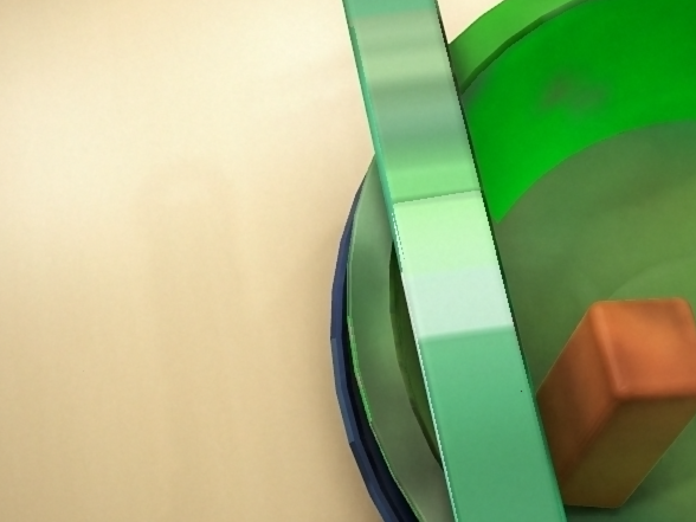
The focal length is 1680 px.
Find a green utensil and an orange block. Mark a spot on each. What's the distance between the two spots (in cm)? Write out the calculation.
Green utensil: at (455, 332), depth ≈ 27.3 cm
Orange block: at (643, 355), depth ≈ 27.3 cm
Offset in the image plane ≈ 3.1 cm
Depth offset = 27.3 - 27.3 = 0.0 cm
Distance = sqrt(offset in the image plane^2 + depth offset^2) = sqrt(3.1^2 + 0.0^2) = 3.1 cm
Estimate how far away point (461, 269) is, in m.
0.278
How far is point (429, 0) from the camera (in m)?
0.304
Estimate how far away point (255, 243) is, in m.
0.354
